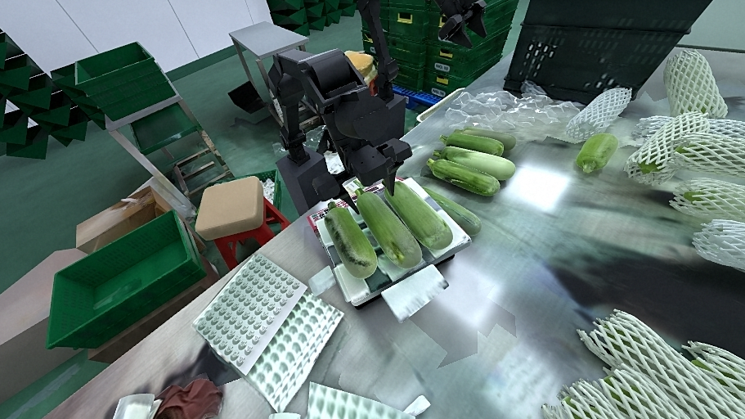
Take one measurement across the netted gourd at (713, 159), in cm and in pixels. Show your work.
True size ~ 9.0 cm
Edges: (711, 174), (717, 135)
Size in pixels = sqrt((717 - 711)**2 + (174 - 135)**2) = 39 px
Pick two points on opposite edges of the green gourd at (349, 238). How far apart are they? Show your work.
True size ~ 6.5 cm
Edges: (335, 247), (362, 231)
Size in pixels = sqrt((362 - 335)**2 + (247 - 231)**2) = 31 px
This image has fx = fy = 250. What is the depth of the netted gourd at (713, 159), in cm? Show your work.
Distance from the camera = focal length * true size / size in pixels = 250 * 9.0 / 39 = 57.7 cm
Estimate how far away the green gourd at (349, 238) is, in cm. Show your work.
Distance from the camera = focal length * true size / size in pixels = 250 * 6.5 / 31 = 52.4 cm
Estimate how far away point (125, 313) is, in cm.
104.6
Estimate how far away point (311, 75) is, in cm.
36.0
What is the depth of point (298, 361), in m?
0.505
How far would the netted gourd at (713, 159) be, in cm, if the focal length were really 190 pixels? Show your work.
Distance from the camera = focal length * true size / size in pixels = 190 * 9.0 / 39 = 43.8 cm
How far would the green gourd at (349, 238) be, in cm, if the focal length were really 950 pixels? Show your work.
Distance from the camera = focal length * true size / size in pixels = 950 * 6.5 / 31 = 199.2 cm
